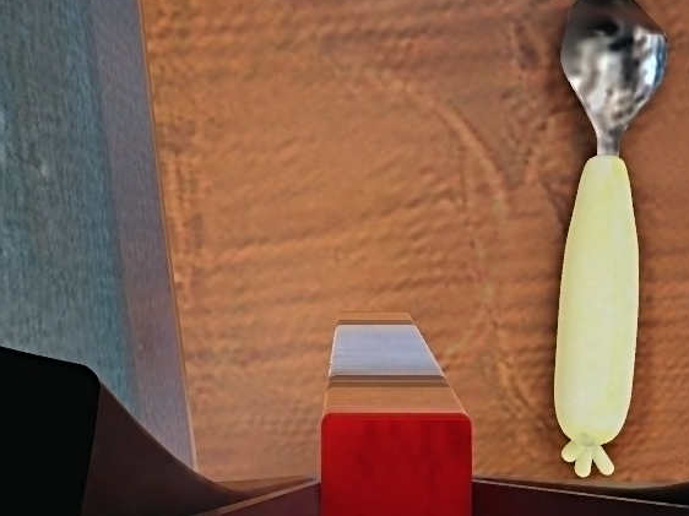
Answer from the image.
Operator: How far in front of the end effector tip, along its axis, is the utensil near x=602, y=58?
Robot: About 11.2cm
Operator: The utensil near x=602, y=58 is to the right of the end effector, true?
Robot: Yes
